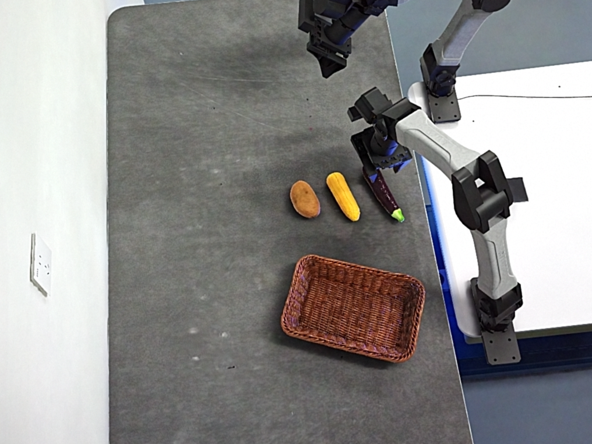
> What's the depth of the brown oval produce at <299, 196> in this frame (m)?
1.8
> What's the depth of pixel <517, 34> in this frame (m)?
3.0
> What's the depth of the brown woven basket at <409, 321> in this frame (m)?
1.7
> What's the depth of pixel <398, 358> in this frame (m)?
1.7
> What's the depth of the yellow corn cob at <338, 183> in this frame (m)?
1.8
> What's the depth of pixel <57, 426> in this frame (m)?
1.3
> Camera-to-pixel <138, 158> range (m)?
1.9
